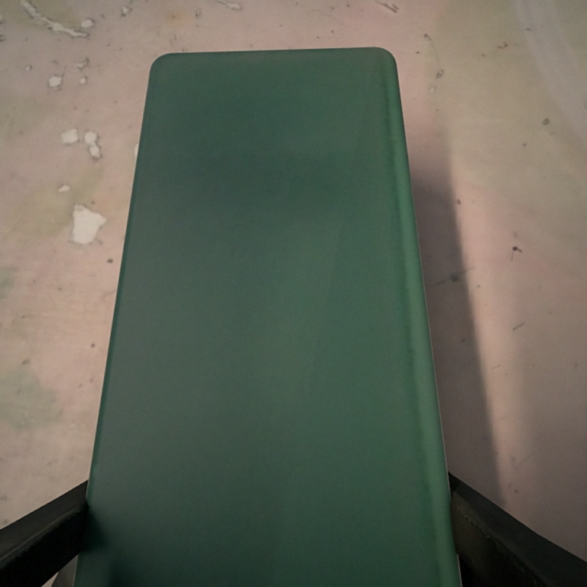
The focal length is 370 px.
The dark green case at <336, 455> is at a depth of 7.3 cm.
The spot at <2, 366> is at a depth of 12.6 cm.
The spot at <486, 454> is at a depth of 11.8 cm.
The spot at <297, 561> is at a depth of 6.8 cm.
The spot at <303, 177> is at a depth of 9.3 cm.
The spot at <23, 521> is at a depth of 6.4 cm.
